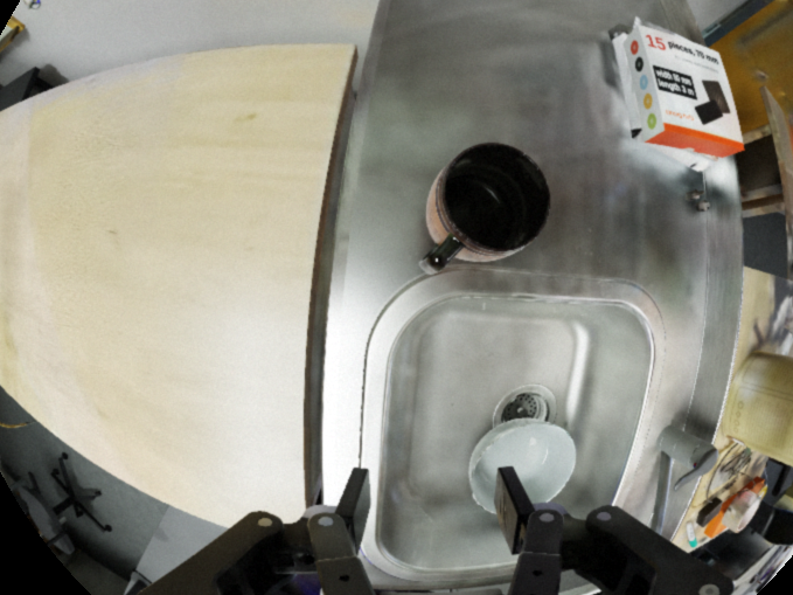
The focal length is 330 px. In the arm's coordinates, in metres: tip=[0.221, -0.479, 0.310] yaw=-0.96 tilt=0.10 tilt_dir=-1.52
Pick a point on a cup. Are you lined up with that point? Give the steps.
Cup: at (486, 181)
Going straight down, the gripper lands at: (405, 340)
Error right in the picture ≈ 0.078 m
Error up in the picture ≈ 0.190 m
Picture right, in the arm's axes = (cos(yaw), sin(yaw)) = (cos(-0.96), sin(-0.96)) = (0.574, -0.819)
Picture up, in the arm's axes = (-sin(yaw), cos(yaw)) = (0.819, 0.574)
Move = error right · picture right + error up · picture up = 0.078 · (0.574, -0.819) + 0.190 · (0.819, 0.574) = (0.200, 0.045) m
Target = tip + move = (0.221, -0.479) + (0.200, 0.045) = (0.421, -0.434) m
Length of the move = √(0.200² + 0.045²) = 0.205 m
Lined up (within 0.02 m)? 0.205 ≥ 0.02, so no
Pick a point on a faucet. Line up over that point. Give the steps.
Faucet: at (666, 481)
Going straight down, the gripper lands at: (405, 340)
Error right in the picture ≈ 0.355 m
Error up in the picture ≈ -0.210 m
Picture right, in the arm's axes = (cos(yaw), sin(yaw)) = (cos(-0.96), sin(-0.96)) = (0.574, -0.819)
Picture up, in the arm's axes = (-sin(yaw), cos(yaw)) = (0.819, 0.574)
Move = error right · picture right + error up · picture up = 0.355 · (0.574, -0.819) + (-0.210) · (0.819, 0.574) = (0.032, -0.411) m
Target = tip + move = (0.221, -0.479) + (0.032, -0.411) = (0.253, -0.890) m
Length of the move = √(0.032² + (-0.411)²) = 0.412 m
Lined up to begin with (within 0.02 m)? 0.412 ≥ 0.02, so no
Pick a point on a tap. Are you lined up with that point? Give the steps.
Tap: at (682, 445)
Going straight down, the gripper lands at: (405, 340)
Error right in the picture ≈ 0.367 m
Error up in the picture ≈ -0.151 m
Picture right, in the arm's axes = (cos(yaw), sin(yaw)) = (cos(-0.96), sin(-0.96)) = (0.574, -0.819)
Picture up, in the arm's axes = (-sin(yaw), cos(yaw)) = (0.819, 0.574)
Move = error right · picture right + error up · picture up = 0.367 · (0.574, -0.819) + (-0.151) · (0.819, 0.574) = (0.087, -0.387) m
Target = tip + move = (0.221, -0.479) + (0.087, -0.387) = (0.308, -0.866) m
Length of the move = √(0.087² + (-0.387)²) = 0.397 m
Lined up (within 0.02 m)? 0.397 ≥ 0.02, so no
